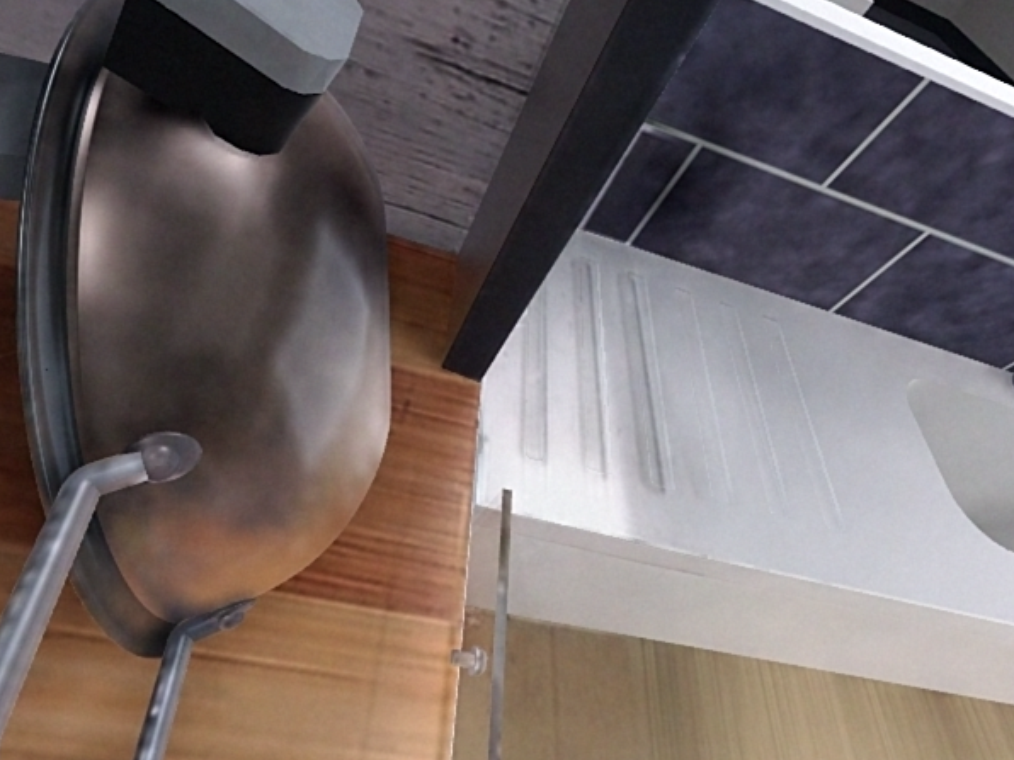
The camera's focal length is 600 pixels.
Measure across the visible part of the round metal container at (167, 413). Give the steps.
Actual size ≈ 4.4 cm
Endpoints: (20, 392), (384, 445)
Size in the image = √((384 - 20)² + (445 - 392)²) = 368 px
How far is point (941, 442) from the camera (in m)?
0.283
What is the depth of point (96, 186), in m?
0.056
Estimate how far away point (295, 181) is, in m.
0.068
